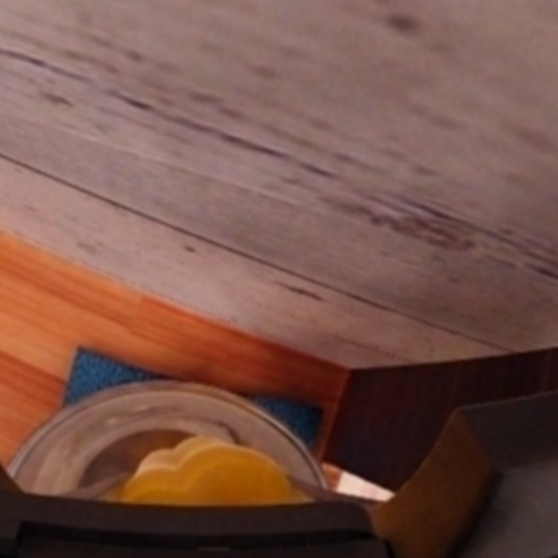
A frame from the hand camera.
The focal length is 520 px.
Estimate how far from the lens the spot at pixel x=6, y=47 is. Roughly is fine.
roughly 6cm
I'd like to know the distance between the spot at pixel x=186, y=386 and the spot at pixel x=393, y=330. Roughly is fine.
roughly 7cm
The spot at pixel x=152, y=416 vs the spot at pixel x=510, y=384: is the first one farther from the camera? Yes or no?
yes
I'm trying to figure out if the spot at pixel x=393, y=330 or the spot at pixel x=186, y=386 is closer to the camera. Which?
the spot at pixel x=393, y=330
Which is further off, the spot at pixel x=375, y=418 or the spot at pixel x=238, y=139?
the spot at pixel x=375, y=418
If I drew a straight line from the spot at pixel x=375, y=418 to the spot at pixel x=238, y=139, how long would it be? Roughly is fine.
roughly 16cm
